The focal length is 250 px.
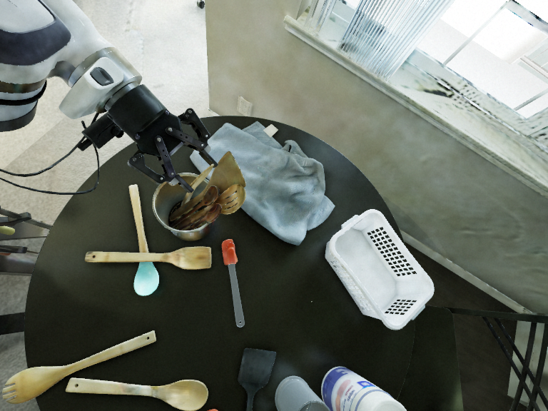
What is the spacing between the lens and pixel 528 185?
0.955 m

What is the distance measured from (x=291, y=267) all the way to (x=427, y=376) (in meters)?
0.822

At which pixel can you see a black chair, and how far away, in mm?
(422, 380), 1023 mm

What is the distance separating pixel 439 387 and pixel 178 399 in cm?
103.7

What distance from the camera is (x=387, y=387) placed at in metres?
0.706

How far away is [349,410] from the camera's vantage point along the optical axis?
1.740ft

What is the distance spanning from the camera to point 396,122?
102.5 cm

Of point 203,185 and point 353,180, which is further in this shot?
point 353,180

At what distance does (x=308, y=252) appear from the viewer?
77.3 centimetres

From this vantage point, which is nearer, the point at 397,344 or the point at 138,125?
the point at 138,125

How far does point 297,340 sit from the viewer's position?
0.692m

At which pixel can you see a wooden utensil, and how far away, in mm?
(205,171), 448 mm

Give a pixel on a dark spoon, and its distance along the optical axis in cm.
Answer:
(212, 217), 56.6 cm

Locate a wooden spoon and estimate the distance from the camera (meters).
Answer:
(182, 397), 0.594 meters

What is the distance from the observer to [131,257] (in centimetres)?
64.1

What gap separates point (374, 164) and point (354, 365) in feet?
3.018

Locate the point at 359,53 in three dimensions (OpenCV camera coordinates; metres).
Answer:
(0.308, -0.545, 0.905)

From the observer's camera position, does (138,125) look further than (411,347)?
No

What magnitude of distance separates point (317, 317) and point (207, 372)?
31.7 centimetres

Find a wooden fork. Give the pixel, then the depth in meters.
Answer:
[27,381], 0.542 meters

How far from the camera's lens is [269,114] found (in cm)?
136.9

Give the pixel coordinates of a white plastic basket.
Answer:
(378, 297)

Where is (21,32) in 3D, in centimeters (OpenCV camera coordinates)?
(-26.2, -17.9, 26.2)
